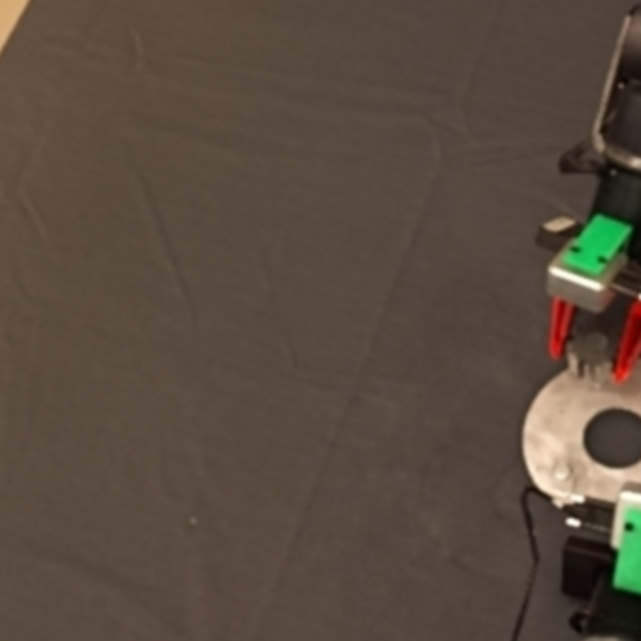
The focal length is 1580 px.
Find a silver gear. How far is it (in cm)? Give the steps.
Location: (596, 361)
Endpoints: (586, 381), (598, 318)
Apparent size = √((598 - 586)² + (381 - 318)²) = 64 px
Actual size ≈ 4.7 cm
Distance from the camera = focal length × actual size / apparent size = 1580 × 4.7 / 64 = 116.0 cm
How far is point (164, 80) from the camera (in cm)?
142.7
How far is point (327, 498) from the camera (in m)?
1.191
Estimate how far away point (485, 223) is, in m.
1.287
